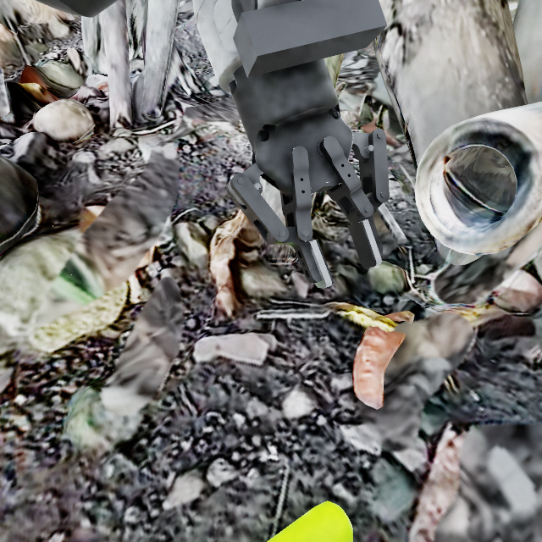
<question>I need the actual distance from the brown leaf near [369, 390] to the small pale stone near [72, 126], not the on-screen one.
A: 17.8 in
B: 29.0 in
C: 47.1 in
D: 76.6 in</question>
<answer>A</answer>
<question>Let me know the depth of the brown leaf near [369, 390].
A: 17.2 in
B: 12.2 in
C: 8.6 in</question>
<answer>B</answer>
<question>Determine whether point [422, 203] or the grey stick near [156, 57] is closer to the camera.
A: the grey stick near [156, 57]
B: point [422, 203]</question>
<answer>B</answer>
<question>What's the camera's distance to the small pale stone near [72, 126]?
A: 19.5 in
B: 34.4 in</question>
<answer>A</answer>
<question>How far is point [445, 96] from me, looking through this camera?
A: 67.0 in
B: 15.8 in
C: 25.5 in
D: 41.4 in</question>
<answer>B</answer>
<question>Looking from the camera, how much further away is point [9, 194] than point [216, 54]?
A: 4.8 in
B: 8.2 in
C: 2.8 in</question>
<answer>C</answer>
